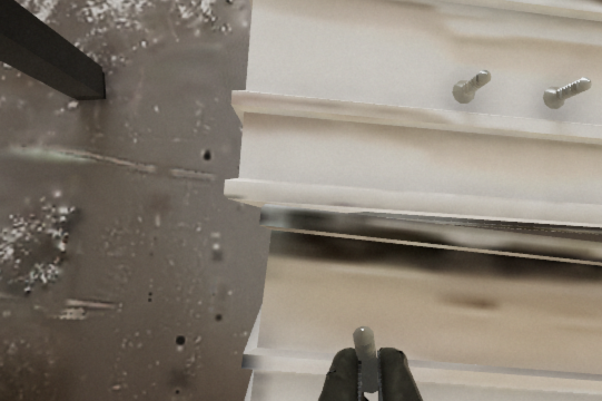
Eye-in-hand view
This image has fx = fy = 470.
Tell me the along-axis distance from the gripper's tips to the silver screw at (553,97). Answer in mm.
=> 80 mm
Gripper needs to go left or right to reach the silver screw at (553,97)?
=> right
